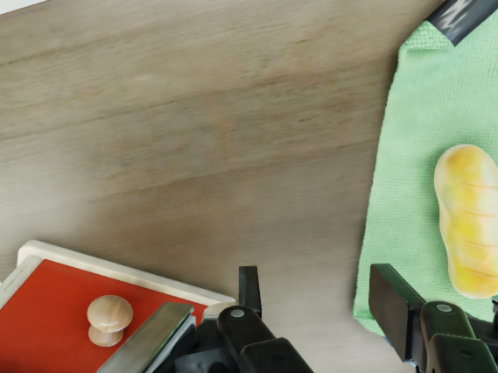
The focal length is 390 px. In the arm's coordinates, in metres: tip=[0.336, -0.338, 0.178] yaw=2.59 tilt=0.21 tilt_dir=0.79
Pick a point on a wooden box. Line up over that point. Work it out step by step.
Wooden box: pixel (24, 256)
Where the gripper would land: (294, 202)
Error right in the picture ≈ -0.171 m
Error up in the picture ≈ -0.031 m
Picture right, in the arm's axes = (cos(yaw), sin(yaw)) = (cos(2.59), sin(2.59)) = (-0.852, 0.524)
Picture up, in the arm's axes = (-sin(yaw), cos(yaw)) = (-0.524, -0.852)
Move = error right · picture right + error up · picture up = -0.171 · (-0.852, 0.524) + (-0.031) · (-0.524, -0.852) = (0.162, -0.063) m
Target = tip + move = (0.336, -0.338) + (0.162, -0.063) = (0.498, -0.401) m
Distance to move = √(0.162² + (-0.063)²) = 0.174 m
Already lined up (within 0.02 m)? 0.174 ≥ 0.02, so no
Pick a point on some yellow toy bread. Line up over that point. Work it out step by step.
Yellow toy bread: pixel (480, 197)
Where the gripper would land: (294, 202)
Error right in the picture ≈ 0.092 m
Error up in the picture ≈ 0.015 m
Picture right, in the arm's axes = (cos(yaw), sin(yaw)) = (cos(2.59), sin(2.59)) = (-0.852, 0.524)
Picture up, in the arm's axes = (-sin(yaw), cos(yaw)) = (-0.524, -0.852)
Move = error right · picture right + error up · picture up = 0.092 · (-0.852, 0.524) + 0.015 · (-0.524, -0.852) = (-0.086, 0.035) m
Target = tip + move = (0.336, -0.338) + (-0.086, 0.035) = (0.250, -0.303) m
Distance to move = √((-0.086)² + 0.035²) = 0.093 m
Already lined up (within 0.02 m)? 0.093 ≥ 0.02, so no
